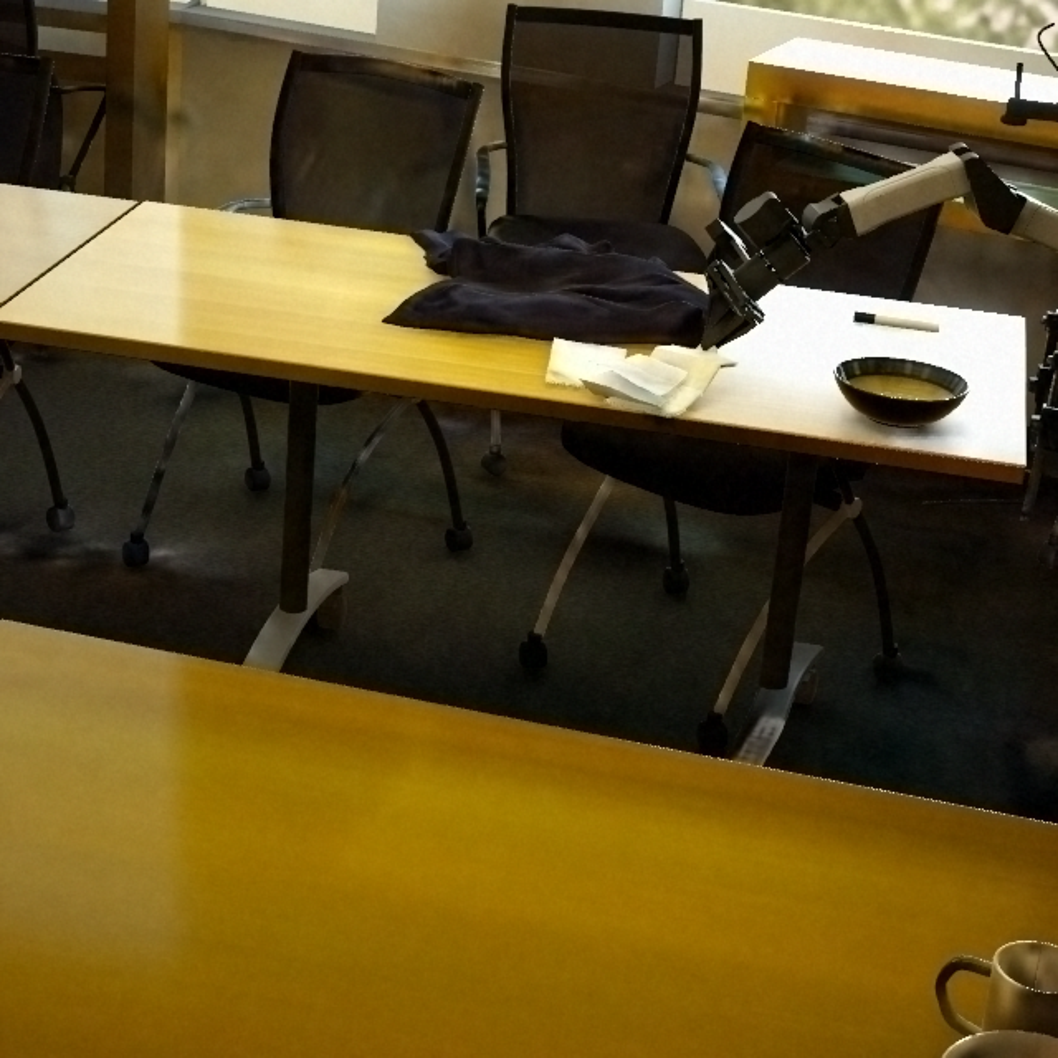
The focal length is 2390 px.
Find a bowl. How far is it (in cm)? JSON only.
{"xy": [885, 387], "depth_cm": 359.2}
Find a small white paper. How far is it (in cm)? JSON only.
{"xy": [648, 374], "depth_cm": 352.2}
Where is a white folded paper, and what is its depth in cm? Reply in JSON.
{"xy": [683, 356], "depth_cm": 355.5}
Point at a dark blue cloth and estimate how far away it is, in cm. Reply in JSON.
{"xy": [658, 300], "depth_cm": 380.8}
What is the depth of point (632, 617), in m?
4.592
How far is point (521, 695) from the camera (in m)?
4.241
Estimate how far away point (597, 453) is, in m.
4.086
